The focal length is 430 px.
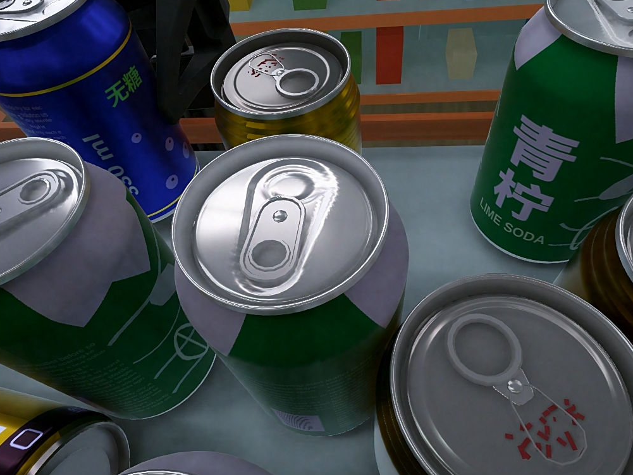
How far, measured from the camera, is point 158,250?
0.485 ft

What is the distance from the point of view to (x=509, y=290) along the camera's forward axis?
119 mm

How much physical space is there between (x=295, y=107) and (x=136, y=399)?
12.9cm

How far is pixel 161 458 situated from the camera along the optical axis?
9.1 centimetres

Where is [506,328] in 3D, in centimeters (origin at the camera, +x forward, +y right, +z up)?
(11.0, 4.8, -2.3)

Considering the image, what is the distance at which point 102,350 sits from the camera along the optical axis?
5.30 inches

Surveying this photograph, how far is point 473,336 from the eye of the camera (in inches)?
4.40

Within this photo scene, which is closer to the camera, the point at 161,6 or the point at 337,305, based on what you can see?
the point at 337,305

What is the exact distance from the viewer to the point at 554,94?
145 millimetres

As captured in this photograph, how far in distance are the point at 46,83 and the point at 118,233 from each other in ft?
0.268

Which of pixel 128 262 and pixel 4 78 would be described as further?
pixel 4 78

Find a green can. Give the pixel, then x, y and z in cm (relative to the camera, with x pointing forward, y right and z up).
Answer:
(278, 314), at (9.3, -0.8, -1.7)

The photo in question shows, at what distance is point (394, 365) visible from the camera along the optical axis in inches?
4.17

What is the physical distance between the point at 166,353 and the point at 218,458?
0.261ft

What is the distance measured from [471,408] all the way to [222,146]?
1115 mm

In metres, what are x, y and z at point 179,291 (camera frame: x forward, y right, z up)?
(0.112, -0.035, -0.014)

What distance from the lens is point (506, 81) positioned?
0.552 feet

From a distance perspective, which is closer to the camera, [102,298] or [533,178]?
[102,298]
